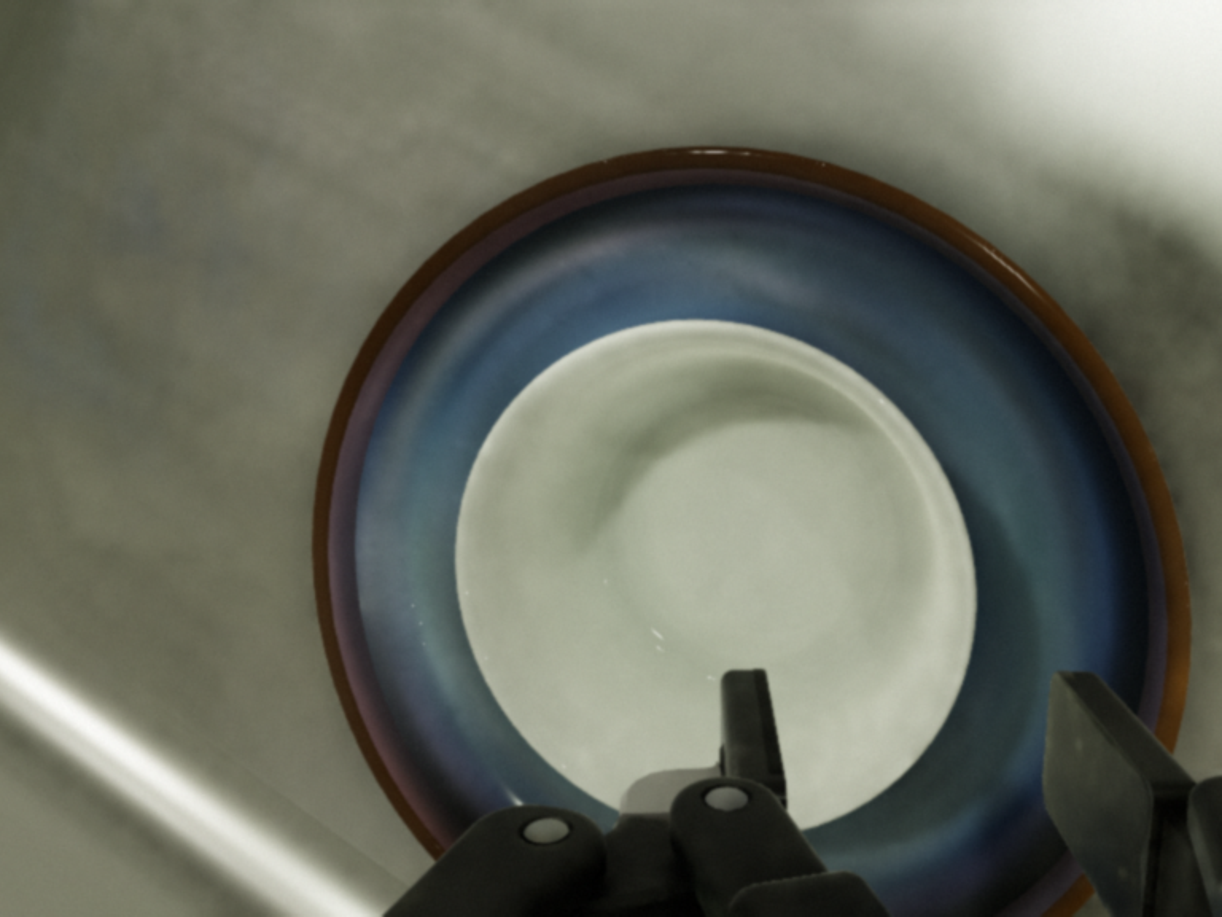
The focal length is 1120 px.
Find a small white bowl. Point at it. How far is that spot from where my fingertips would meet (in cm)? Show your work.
Where the fingertips would meet: pixel (904, 727), depth ~ 16.7 cm
Small white bowl: pixel (629, 534), depth ~ 29.3 cm
Forward = object depth - fingertip depth = 29.3 - 16.7 = 12.6 cm
Right of the fingertips ~ -5.1 cm
Down from the fingertips ~ -2.0 cm
Distance = sqrt(forward**2 + right**2 + down**2) = sqrt(12.6**2 + (-5.1)**2 + (-2.0)**2) = 13.7 cm
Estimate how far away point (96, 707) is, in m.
0.35
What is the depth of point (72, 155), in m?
0.32
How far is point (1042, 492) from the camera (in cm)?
26.6
